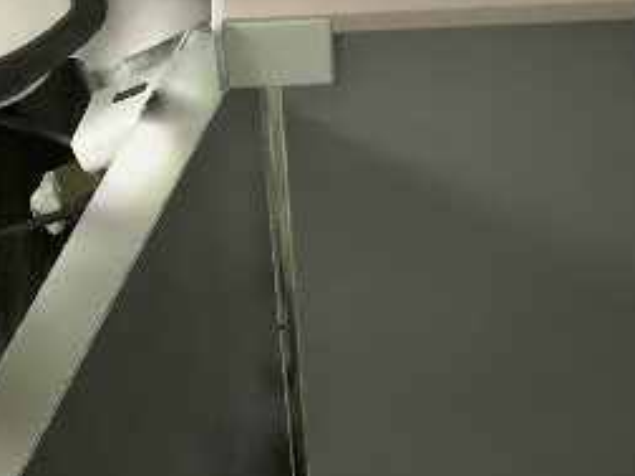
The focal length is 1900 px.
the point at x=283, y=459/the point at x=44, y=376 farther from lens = the point at x=283, y=459
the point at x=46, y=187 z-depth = 107.8 cm
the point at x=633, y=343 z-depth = 90.0 cm
